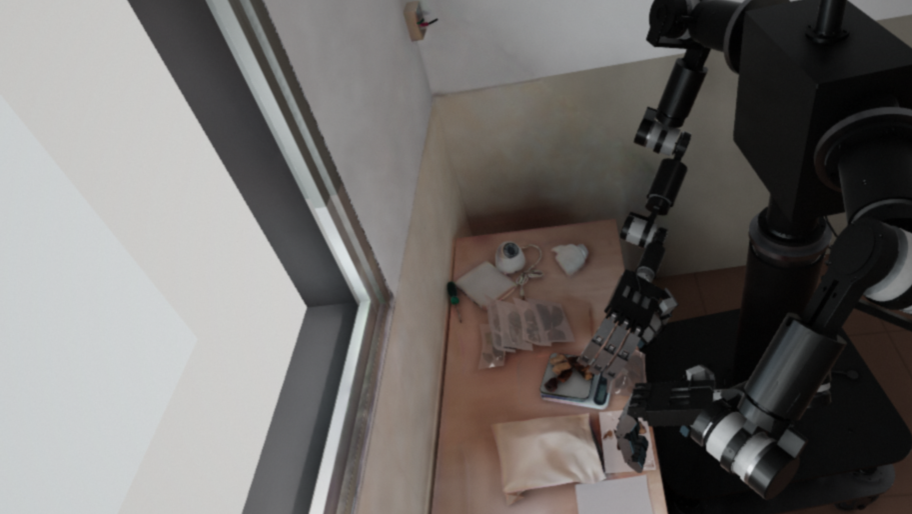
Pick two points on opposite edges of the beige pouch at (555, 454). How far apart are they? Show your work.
Actual size ~ 23.6 cm
Edges: (500, 464), (600, 446)
Apparent size = sqrt((600 - 500)**2 + (464 - 446)**2) = 102 px
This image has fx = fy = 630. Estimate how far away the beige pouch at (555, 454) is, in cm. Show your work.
Distance = focal length * actual size / apparent size = 630 * 23.6 / 102 = 145.8 cm
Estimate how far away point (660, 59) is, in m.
1.964
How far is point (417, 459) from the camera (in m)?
1.412
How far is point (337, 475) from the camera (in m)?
1.035
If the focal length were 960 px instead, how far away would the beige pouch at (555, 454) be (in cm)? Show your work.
Distance = focal length * actual size / apparent size = 960 * 23.6 / 102 = 222.1 cm
